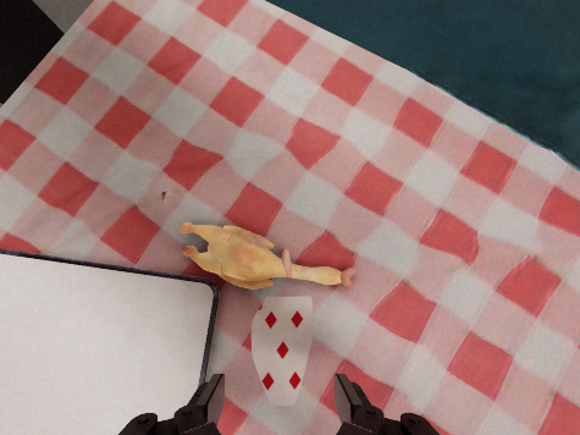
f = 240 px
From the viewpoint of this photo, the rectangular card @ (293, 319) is twenty-one centimetres away.
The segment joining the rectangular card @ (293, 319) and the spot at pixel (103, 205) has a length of twenty-one centimetres.
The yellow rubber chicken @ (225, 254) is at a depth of eighteen centimetres.
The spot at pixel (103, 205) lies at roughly twenty-two centimetres from the camera.
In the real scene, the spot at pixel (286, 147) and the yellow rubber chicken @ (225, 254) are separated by twelve centimetres, point to point.
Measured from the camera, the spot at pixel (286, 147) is twenty-three centimetres away.
